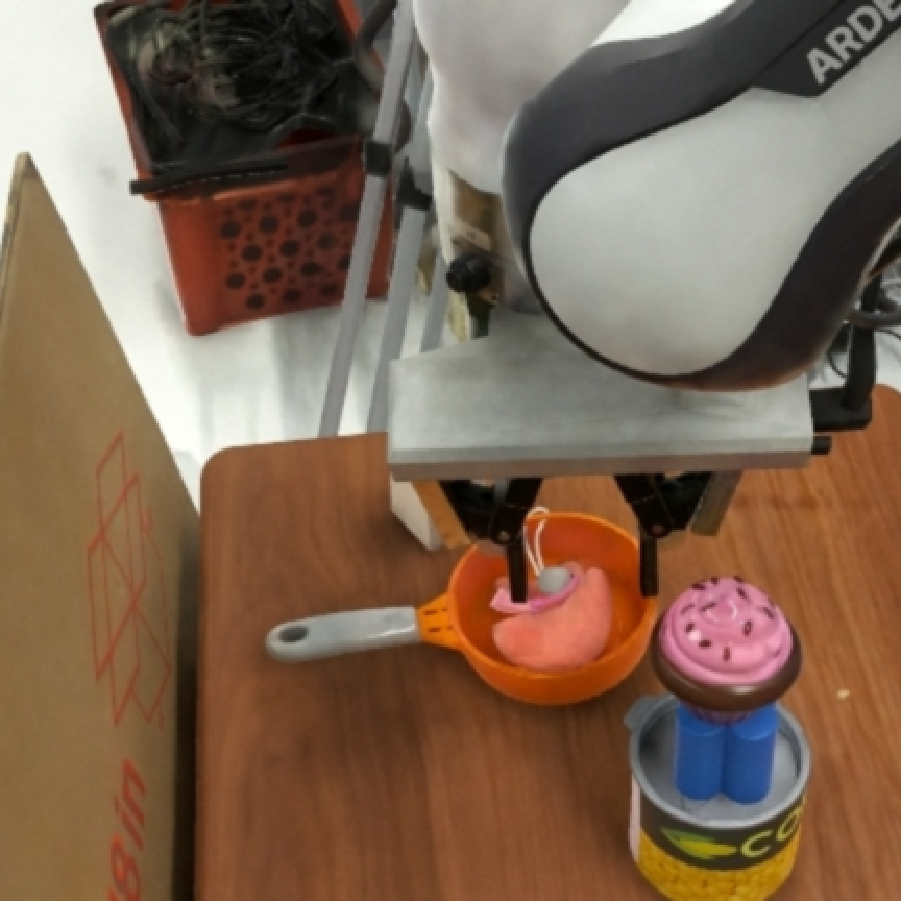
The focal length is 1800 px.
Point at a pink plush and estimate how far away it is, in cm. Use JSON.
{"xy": [570, 599], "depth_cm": 73.4}
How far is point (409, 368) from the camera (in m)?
0.578
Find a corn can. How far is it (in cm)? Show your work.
Pixel: (693, 864)
Edge pixels: (630, 835), (796, 847)
Apparent size = sqrt((796 - 630)**2 + (847 - 835)**2) = 166 px
Actual size ~ 6.3 cm
Distance = focal length * actual size / apparent size = 1800 * 6.3 / 166 = 68.3 cm
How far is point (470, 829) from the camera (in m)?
0.715
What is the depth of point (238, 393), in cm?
204.6
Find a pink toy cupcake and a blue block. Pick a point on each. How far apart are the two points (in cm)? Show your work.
Pink toy cupcake: pixel (726, 662), depth ~ 60.1 cm
Blue block: pixel (701, 758), depth ~ 63.9 cm
Difference in the image plane ~ 3.9 cm
Depth difference = 63.9 - 60.1 = 3.8 cm
Distance = sqrt(difference in the image plane**2 + depth difference**2) = sqrt(3.9**2 + 3.8**2) = 5.4 cm
